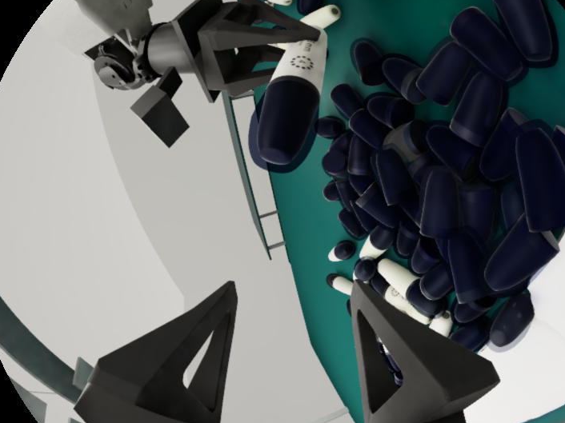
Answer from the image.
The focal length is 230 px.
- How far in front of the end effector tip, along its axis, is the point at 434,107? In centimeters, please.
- 13.6 centimeters.
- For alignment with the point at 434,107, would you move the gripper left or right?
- Right.
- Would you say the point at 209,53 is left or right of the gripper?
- Left.
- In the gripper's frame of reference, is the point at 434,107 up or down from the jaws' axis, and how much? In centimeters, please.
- Up by 9.6 centimeters.
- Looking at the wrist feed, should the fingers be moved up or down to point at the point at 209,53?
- Up.
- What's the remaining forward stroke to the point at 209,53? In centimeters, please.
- 10.1 centimeters.
